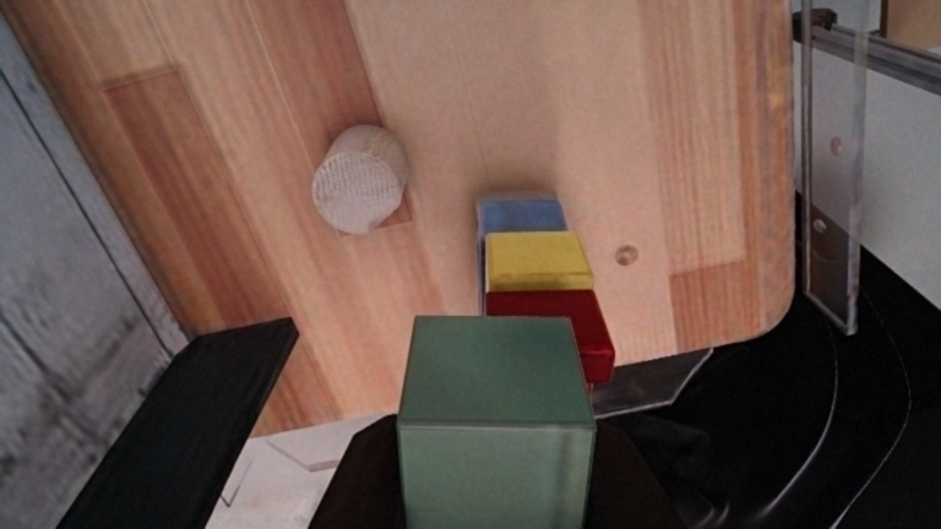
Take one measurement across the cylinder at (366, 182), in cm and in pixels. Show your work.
Physical size: about 2.7 cm
Edge pixels: (324, 157), (400, 202)
Size in pixels = sqrt((400 - 324)^2 + (202 - 157)^2) = 88 px
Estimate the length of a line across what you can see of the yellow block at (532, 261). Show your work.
Physical size: about 2.8 cm
Edge pixels: (485, 262), (588, 260)
Size in pixels = sqrt((588 - 485)^2 + (262 - 260)^2) = 103 px
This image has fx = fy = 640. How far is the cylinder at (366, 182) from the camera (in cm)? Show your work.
Distance = focal length * physical size / size in pixels = 640 * 2.7 / 88 = 19.6 cm
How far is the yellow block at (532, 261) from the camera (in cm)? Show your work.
Distance = focal length * physical size / size in pixels = 640 * 2.8 / 103 = 17.4 cm
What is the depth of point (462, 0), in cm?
20.4
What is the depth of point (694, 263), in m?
0.251
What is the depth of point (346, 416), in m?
0.287
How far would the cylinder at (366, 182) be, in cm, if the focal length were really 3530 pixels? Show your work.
Distance = focal length * physical size / size in pixels = 3530 * 2.7 / 88 = 108.3 cm
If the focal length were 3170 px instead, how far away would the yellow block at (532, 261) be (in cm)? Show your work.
Distance = focal length * physical size / size in pixels = 3170 * 2.8 / 103 = 86.2 cm
